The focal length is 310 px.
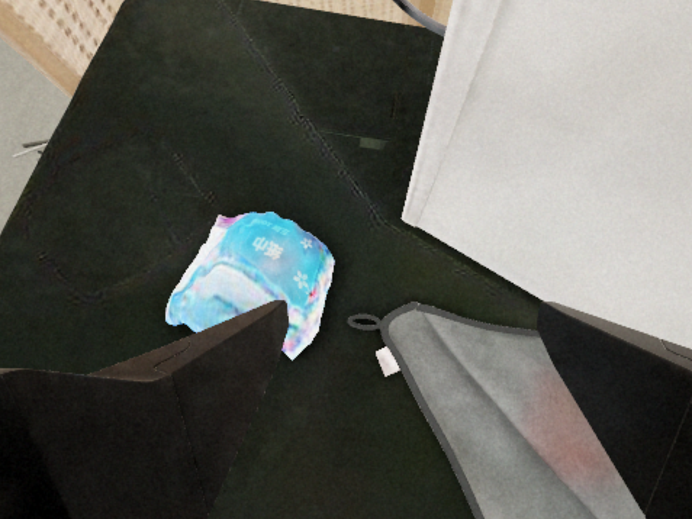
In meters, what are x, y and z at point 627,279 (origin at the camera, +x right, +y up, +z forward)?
(0.193, -0.014, 0.188)

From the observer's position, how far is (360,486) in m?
0.284

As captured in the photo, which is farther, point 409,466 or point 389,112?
point 389,112

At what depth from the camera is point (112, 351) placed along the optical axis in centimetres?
33.7

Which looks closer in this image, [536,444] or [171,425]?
[171,425]

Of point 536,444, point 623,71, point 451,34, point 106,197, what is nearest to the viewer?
point 623,71

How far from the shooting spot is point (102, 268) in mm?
364

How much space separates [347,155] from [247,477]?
34.6 centimetres

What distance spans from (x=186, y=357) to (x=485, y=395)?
0.303 m

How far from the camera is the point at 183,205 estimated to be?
1.248ft

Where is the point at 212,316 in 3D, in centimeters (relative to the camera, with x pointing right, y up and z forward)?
(-11.2, -5.2, 29.9)

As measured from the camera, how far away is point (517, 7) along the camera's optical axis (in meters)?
0.110

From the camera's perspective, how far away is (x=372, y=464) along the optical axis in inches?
11.33

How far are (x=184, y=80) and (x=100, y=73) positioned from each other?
0.101m

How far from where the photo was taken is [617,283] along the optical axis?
0.647ft

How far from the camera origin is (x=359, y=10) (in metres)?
0.860

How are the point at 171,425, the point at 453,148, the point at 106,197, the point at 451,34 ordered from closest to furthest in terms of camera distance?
the point at 171,425, the point at 451,34, the point at 453,148, the point at 106,197

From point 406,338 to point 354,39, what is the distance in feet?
1.345

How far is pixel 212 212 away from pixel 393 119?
24.5cm

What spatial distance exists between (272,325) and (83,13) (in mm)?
692

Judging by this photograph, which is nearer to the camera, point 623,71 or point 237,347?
point 237,347

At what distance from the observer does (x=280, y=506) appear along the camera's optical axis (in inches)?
11.23

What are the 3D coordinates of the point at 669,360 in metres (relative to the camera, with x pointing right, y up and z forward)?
(0.066, -0.021, 0.054)
